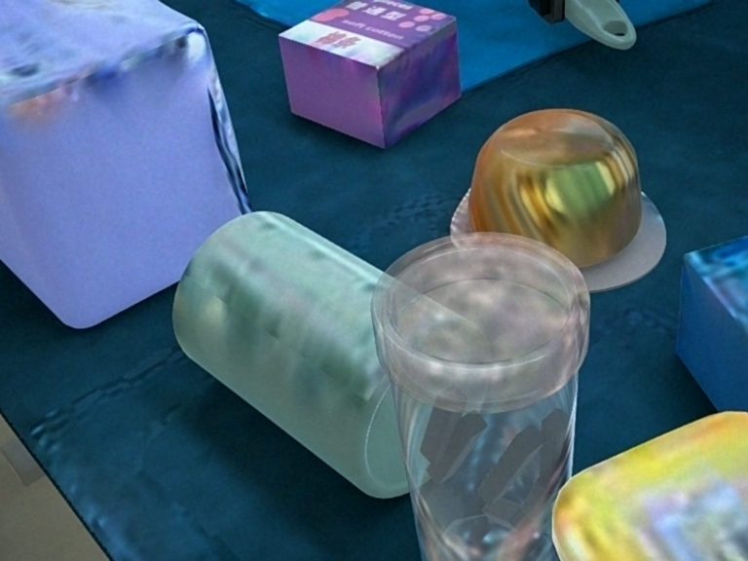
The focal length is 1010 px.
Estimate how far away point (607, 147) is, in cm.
40.6
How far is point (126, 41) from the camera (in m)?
0.385
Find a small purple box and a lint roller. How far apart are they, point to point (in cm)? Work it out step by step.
Small purple box: at (407, 61), depth ≈ 49.7 cm
Lint roller: at (598, 18), depth ≈ 53.8 cm
Gap across the image ≈ 10.8 cm
Depth gap = 53.8 − 49.7 = 4.1 cm
Total distance = √(gap across the image² + depth gap²) = √(10.8² + 4.1²) = 11.6 cm
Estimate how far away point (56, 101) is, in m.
0.367
